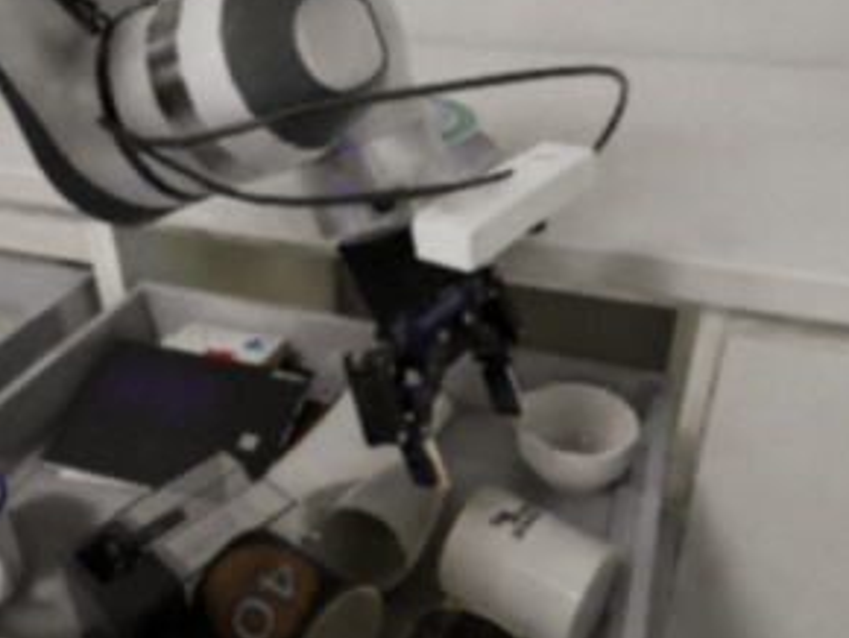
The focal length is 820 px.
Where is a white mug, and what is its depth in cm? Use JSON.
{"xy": [534, 575], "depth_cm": 51.7}
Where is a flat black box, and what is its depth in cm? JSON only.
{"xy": [185, 419], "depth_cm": 73.3}
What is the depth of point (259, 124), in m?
0.34
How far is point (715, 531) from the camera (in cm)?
71.8
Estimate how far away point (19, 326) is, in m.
0.80
